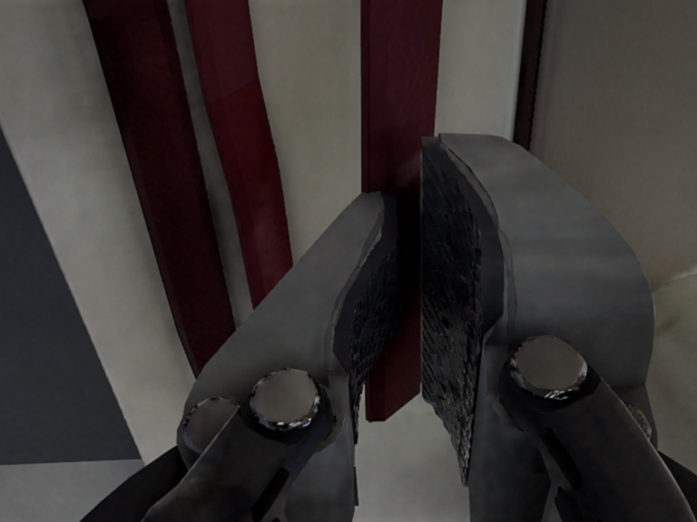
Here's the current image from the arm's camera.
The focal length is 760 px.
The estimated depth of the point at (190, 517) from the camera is 0.069 m.
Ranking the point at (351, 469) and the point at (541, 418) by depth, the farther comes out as the point at (351, 469).
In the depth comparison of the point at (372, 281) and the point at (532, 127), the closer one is the point at (372, 281).
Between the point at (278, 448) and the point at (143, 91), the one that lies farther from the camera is the point at (143, 91).
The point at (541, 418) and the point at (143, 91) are 0.112 m apart.
